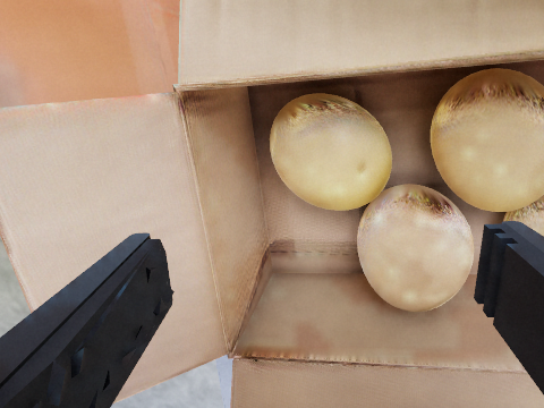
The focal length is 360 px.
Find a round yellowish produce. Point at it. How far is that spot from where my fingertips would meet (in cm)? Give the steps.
Where the fingertips would meet: at (326, 266), depth ≈ 6.9 cm
Round yellowish produce: at (423, 272), depth ≈ 14.8 cm
Ahead = object depth − fingertip depth = 14.8 − 6.9 = 7.9 cm
Right of the fingertips ≈ 4.3 cm
Down from the fingertips ≈ 1.6 cm
Straight-line distance = √(ahead² + right² + down²) = √(7.9² + 4.3² + 1.6²) = 9.1 cm
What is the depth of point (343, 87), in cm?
17.1
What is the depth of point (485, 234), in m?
0.065
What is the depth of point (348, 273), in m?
0.205
